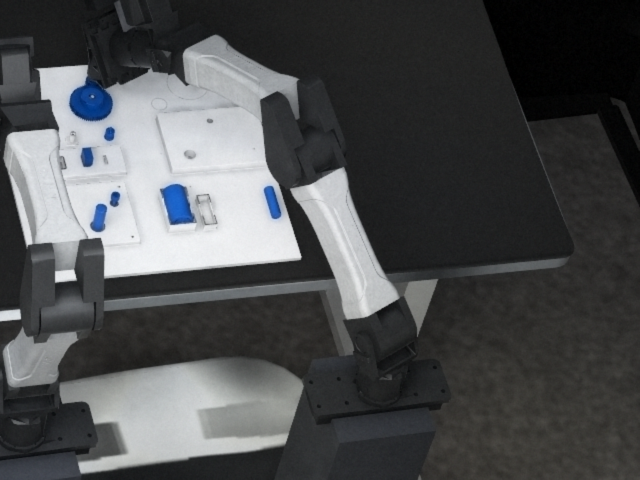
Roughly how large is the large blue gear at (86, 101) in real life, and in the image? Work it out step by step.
Physical span: about 6.2 cm
Opposite edges: (70, 100), (112, 105)
Apparent span = sqrt((112 - 70)^2 + (105 - 100)^2) = 42 px
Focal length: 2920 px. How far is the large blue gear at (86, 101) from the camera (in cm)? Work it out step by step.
Depth = focal length * physical span / apparent span = 2920 * 6.2 / 42 = 431.0 cm
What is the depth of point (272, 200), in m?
4.16
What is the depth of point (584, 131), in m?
5.43
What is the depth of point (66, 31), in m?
4.32
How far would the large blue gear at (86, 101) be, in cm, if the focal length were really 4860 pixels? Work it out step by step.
Depth = focal length * physical span / apparent span = 4860 * 6.2 / 42 = 717.4 cm
